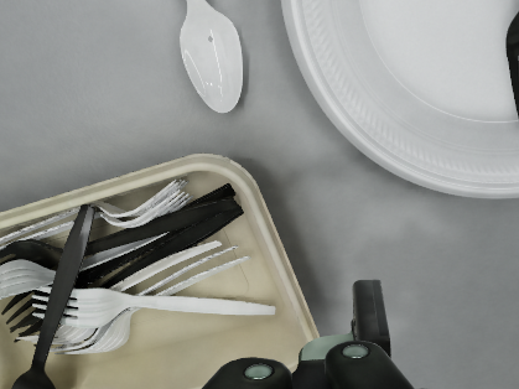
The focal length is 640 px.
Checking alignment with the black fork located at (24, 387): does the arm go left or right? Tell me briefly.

Hmm, left.

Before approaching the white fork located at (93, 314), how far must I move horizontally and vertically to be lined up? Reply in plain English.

17.8 centimetres left and 9.2 centimetres down to line up with the white fork located at (93, 314).

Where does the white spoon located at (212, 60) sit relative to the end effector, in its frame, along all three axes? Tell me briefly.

Looks like 9.9 centimetres left, 5.2 centimetres up and 18.9 centimetres forward.

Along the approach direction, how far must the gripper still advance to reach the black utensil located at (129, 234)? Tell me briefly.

Something like 19.0 centimetres.

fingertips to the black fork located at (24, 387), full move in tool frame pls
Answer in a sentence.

Measured from the fingertips in the gripper frame, the black fork located at (24, 387) lies 22.9 centimetres left, 14.4 centimetres down and 18.8 centimetres forward.

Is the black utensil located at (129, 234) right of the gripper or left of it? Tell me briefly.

Should be left.

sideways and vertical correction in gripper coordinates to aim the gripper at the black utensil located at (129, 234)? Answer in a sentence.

To center the black utensil located at (129, 234) on the tool axis, the gripper moves 15.2 centimetres left and 4.4 centimetres down.

